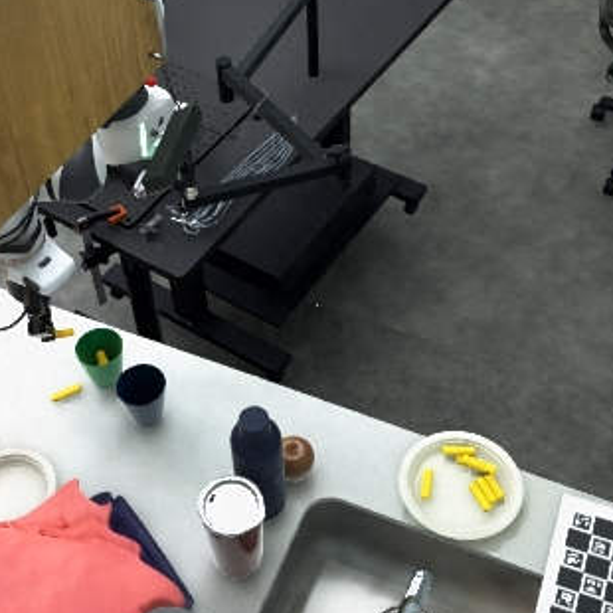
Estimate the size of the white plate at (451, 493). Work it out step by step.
Actual span ~ 18.0 cm
Opposite edges: (399, 485), (523, 485)
Span in the image = 523 - 399 = 124 px
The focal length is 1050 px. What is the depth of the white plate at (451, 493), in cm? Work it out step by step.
Depth = focal length * actual span / span in the image = 1050 * 18.0 / 124 = 152.4 cm
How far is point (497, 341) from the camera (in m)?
2.819
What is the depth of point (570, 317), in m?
2.856
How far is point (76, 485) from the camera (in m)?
1.574
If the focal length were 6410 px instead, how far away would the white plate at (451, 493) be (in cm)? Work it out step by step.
Depth = focal length * actual span / span in the image = 6410 * 18.0 / 124 = 930.5 cm
